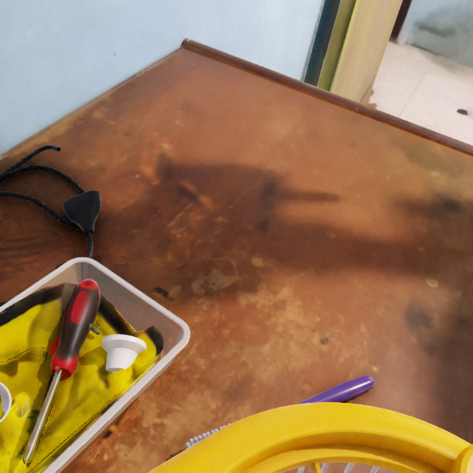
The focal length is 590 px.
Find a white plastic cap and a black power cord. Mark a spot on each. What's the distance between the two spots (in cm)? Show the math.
White plastic cap: pixel (121, 352), depth ≈ 40.1 cm
Black power cord: pixel (75, 210), depth ≈ 52.5 cm
Offset in the image plane ≈ 12.2 cm
Depth offset = 52.5 - 40.1 = 12.4 cm
Straight-line distance = √(offset in the image plane² + depth offset²) = √(12.2² + 12.4²) = 17.4 cm
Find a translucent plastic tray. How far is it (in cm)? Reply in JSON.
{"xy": [138, 311], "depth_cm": 44.7}
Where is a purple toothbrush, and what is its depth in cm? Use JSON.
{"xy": [348, 392], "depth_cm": 43.8}
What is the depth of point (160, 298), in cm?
48.9
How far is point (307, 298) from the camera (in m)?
0.516
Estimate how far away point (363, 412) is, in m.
0.299
